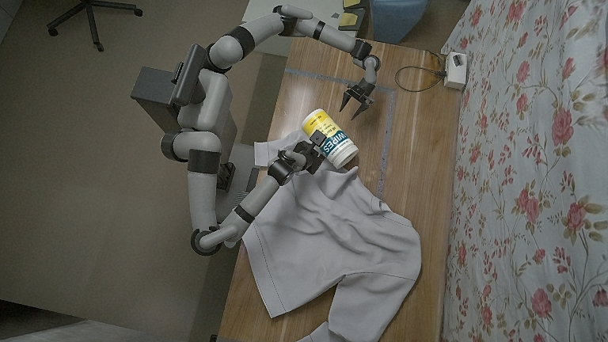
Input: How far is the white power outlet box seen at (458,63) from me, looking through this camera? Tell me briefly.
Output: 1.49 m from the camera.
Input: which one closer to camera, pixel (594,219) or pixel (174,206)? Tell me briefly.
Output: Pixel (594,219) is closest.
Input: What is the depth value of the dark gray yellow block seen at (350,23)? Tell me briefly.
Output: It's about 2.24 m away.
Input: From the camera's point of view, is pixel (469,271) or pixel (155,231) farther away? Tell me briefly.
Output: I'd go with pixel (155,231).
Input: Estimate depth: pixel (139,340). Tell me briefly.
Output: It's roughly 1.85 m from the lens.
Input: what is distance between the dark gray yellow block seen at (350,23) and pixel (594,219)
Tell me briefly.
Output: Roughly 1.87 m in a straight line.
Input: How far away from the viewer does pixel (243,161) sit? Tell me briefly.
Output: Depth: 2.12 m.
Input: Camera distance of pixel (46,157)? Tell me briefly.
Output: I'd say 2.31 m.
